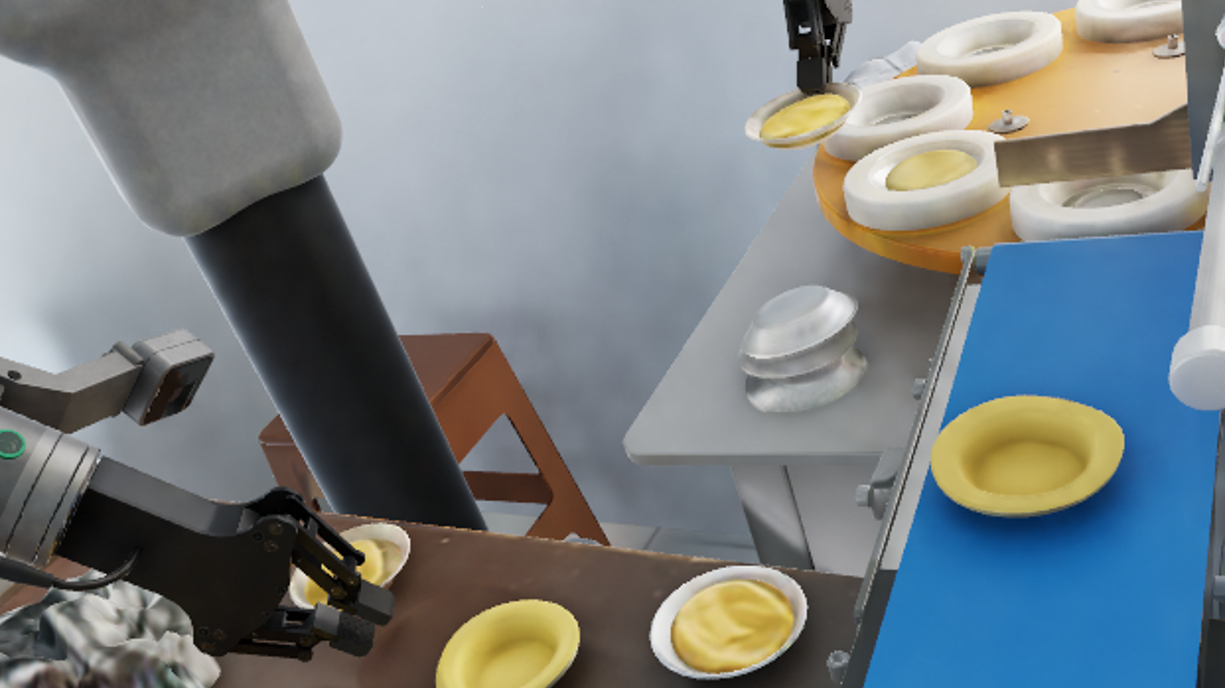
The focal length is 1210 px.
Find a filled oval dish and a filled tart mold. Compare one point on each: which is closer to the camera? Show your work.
Filled oval dish: pixel (778, 129), depth ≈ 76.3 cm
Filled tart mold: pixel (730, 618), depth ≈ 57.1 cm
Comparison: 57.1 < 76.3
Closer: filled tart mold
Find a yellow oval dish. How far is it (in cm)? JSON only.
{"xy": [507, 655], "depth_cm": 61.9}
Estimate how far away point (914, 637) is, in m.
0.48
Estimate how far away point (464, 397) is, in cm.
172.2
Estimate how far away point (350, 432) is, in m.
1.09
